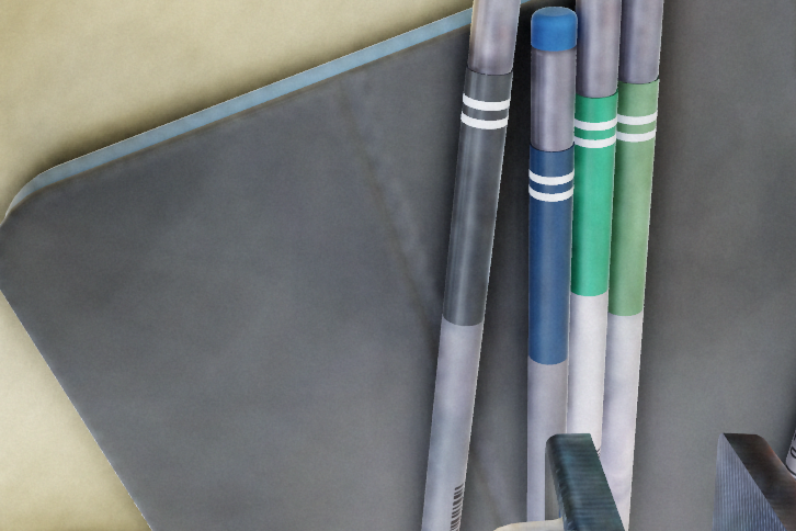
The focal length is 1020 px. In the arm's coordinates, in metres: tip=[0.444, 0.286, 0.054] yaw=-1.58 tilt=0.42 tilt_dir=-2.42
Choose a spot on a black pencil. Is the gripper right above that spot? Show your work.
Black pencil: pixel (436, 519)
Spot straight below the gripper: (588, 387)
Error right in the picture ≈ -0.030 m
Error up in the picture ≈ -0.026 m
Picture right, in the arm's axes = (cos(yaw), sin(yaw)) = (cos(-1.58), sin(-1.58)) = (-0.009, -1.000)
Picture up, in the arm's axes = (-sin(yaw), cos(yaw)) = (1.000, -0.009)
Move = error right * picture right + error up * picture up = -0.030 * (-0.009, -1.000) + (-0.026) * (1.000, -0.009) = (-0.026, 0.030) m
New position = tip + move = (0.444, 0.286) + (-0.026, 0.030) = (0.418, 0.316) m
Length of the move = sqrt((-0.026)^2 + 0.030^2) = 0.040 m
Lined up (within 0.02 m)? 0.040 >= 0.02, so no
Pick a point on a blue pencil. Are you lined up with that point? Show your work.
Blue pencil: pixel (542, 393)
Spot straight below the gripper: (588, 387)
Error right in the picture ≈ -0.009 m
Error up in the picture ≈ 0.000 m
Picture right, in the arm's axes = (cos(yaw), sin(yaw)) = (cos(-1.58), sin(-1.58)) = (-0.009, -1.000)
Picture up, in the arm's axes = (-sin(yaw), cos(yaw)) = (1.000, -0.009)
Move = error right * picture right + error up * picture up = -0.009 * (-0.009, -1.000) + 0.000 * (1.000, -0.009) = (0.000, 0.009) m
New position = tip + move = (0.444, 0.286) + (0.000, 0.009) = (0.444, 0.295) m
Length of the move = sqrt(0.000^2 + 0.009^2) = 0.009 m
Lined up (within 0.02 m)? 0.009 < 0.02, so yes
